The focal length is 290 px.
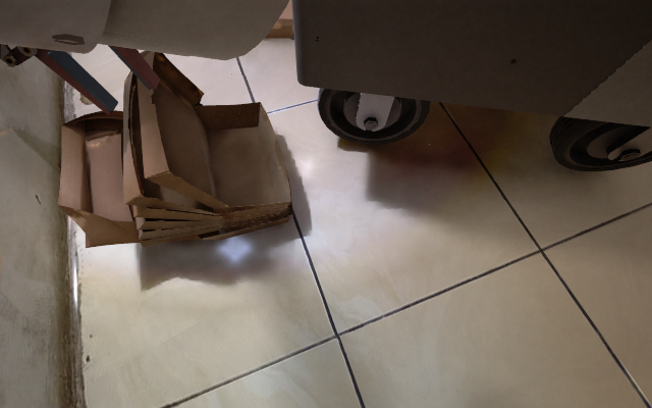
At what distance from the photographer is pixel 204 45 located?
0.192ft

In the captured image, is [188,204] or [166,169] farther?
[188,204]

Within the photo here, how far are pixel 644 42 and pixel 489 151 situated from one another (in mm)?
311

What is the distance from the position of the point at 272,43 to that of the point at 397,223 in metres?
0.473

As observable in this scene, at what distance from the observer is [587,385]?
0.381 m

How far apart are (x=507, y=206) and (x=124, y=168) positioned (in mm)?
549

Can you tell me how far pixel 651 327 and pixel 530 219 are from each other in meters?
0.208

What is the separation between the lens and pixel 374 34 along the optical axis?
24.6cm

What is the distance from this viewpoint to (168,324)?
15.51 inches

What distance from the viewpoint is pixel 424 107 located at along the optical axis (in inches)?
16.15

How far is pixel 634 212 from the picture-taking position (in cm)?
48.8

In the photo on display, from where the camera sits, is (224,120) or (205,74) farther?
(205,74)

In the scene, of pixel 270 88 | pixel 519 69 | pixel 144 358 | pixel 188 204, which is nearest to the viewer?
pixel 519 69

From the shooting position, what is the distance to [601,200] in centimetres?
49.6

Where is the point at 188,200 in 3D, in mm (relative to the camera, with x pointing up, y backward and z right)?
(4, -349, -165)

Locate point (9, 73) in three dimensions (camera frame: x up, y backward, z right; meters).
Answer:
(0.190, -0.424, -0.463)

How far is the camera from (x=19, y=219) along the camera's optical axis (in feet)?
1.185
